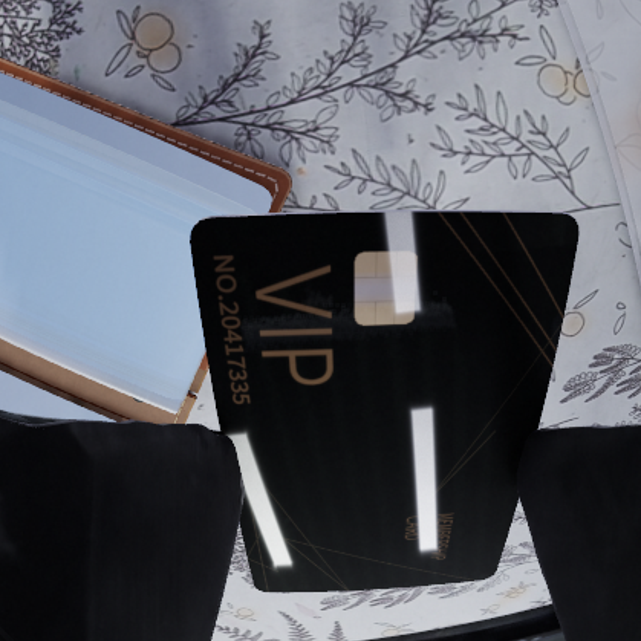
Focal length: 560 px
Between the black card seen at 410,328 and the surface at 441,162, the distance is 7.9 cm.
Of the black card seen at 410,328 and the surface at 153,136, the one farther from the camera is the surface at 153,136.
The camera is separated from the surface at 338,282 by 7.6 cm.
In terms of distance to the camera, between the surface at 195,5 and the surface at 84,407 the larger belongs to the surface at 84,407.
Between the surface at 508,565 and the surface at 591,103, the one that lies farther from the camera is the surface at 508,565.
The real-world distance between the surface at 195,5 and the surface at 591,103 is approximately 10.9 cm.
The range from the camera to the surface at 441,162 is 14.3 cm.
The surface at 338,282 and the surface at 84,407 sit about 13.0 cm from each other.
